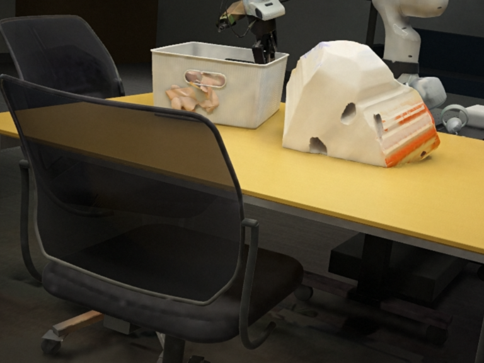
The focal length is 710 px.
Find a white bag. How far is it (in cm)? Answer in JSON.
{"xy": [344, 118], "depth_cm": 151.1}
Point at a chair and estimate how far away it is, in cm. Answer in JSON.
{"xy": [186, 218], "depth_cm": 124.1}
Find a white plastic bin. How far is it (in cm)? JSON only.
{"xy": [257, 91], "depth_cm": 168.1}
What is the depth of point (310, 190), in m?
1.255
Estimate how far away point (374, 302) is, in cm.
240.9
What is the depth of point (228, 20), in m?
1.768
